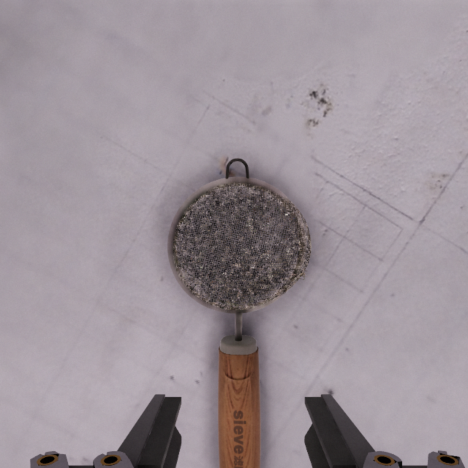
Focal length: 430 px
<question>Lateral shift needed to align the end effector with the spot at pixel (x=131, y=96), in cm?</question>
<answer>About 5.4 cm to the left, I think.</answer>
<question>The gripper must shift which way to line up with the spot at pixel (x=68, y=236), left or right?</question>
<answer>I'd say left.</answer>
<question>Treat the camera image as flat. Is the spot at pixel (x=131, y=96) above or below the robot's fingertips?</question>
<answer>The spot at pixel (x=131, y=96) appears above the robot's fingertips in the camera image.</answer>
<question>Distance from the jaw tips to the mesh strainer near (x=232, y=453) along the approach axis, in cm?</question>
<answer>2.8 cm forward.</answer>
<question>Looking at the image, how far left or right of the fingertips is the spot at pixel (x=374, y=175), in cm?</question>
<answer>I'd say 6.7 cm to the right.</answer>
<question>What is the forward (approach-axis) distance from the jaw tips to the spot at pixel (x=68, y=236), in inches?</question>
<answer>1.0 in in the pointing direction.</answer>
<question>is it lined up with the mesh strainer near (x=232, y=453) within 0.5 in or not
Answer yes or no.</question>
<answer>No</answer>
